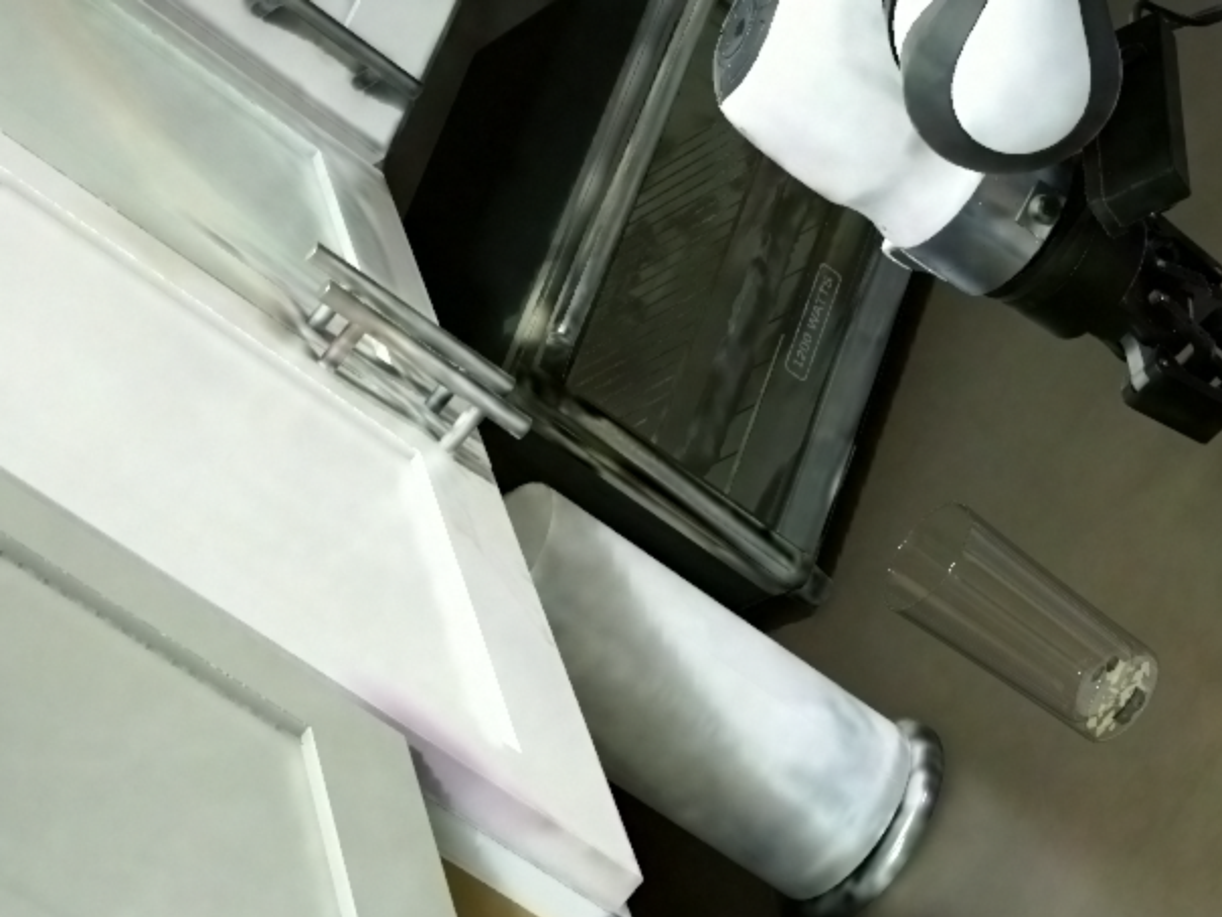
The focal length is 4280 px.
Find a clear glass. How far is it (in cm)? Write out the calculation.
Position in the image: (1065, 658)
Edge pixels: (903, 540), (1148, 704)
Apparent size = sqrt((1148 - 903)^2 + (704 - 540)^2) = 295 px
Physical size: about 17.1 cm
Distance = focal length * physical size / apparent size = 4280 * 17.1 / 295 = 248.1 cm
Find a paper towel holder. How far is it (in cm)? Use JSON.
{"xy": [846, 897], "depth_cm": 261.0}
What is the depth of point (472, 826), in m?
1.780
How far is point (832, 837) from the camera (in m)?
2.594
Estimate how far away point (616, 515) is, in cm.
283.1
